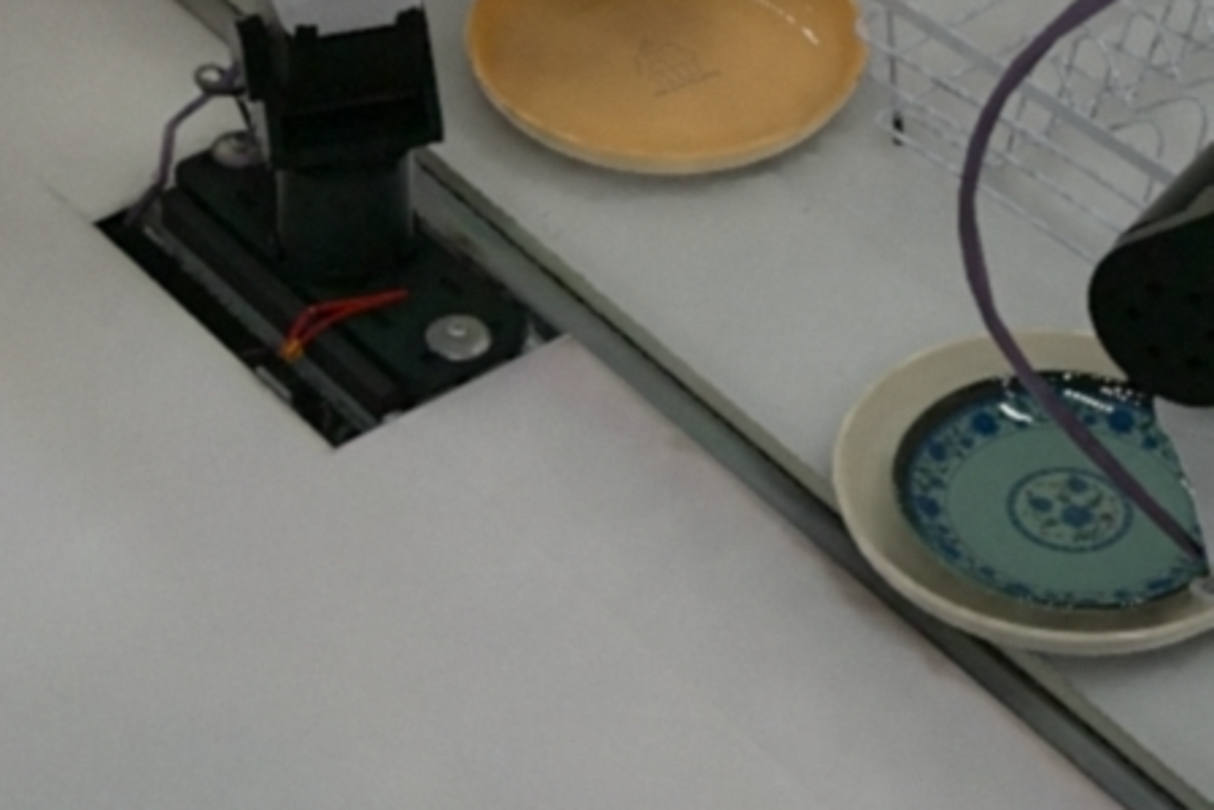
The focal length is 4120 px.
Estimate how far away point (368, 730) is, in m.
1.689
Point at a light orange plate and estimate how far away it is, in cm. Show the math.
Position in the image: (627, 25)
Opposite edges: (467, 47), (865, 54)
Size in the image = √((865 − 467)² + (54 − 47)²) = 398 px
Actual size ≈ 19.6 cm
Distance from the camera = focal length × actual size ÷ size in the image = 4120 × 19.6 ÷ 398 = 202.9 cm
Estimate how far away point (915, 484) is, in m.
1.777
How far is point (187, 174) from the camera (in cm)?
196.6
